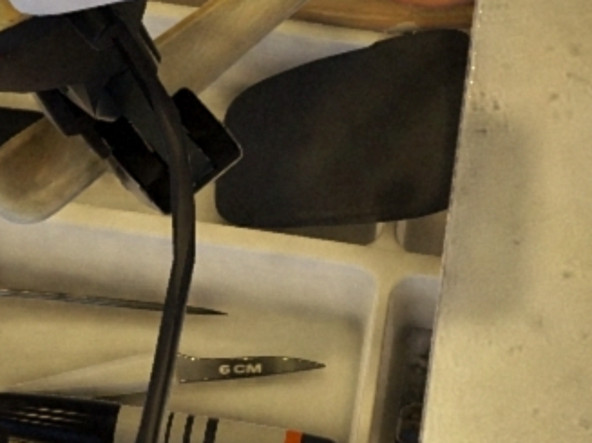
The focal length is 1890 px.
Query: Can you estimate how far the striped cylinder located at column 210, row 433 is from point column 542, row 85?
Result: 19.6 centimetres
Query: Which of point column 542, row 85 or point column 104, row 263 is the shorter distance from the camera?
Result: point column 542, row 85
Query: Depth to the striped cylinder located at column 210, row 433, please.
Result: 72.9 centimetres
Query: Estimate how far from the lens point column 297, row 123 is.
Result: 77.0 centimetres
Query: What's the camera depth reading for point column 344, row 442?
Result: 74.3 centimetres
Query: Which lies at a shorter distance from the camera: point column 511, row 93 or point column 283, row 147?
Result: point column 511, row 93
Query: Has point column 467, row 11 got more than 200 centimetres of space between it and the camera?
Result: no
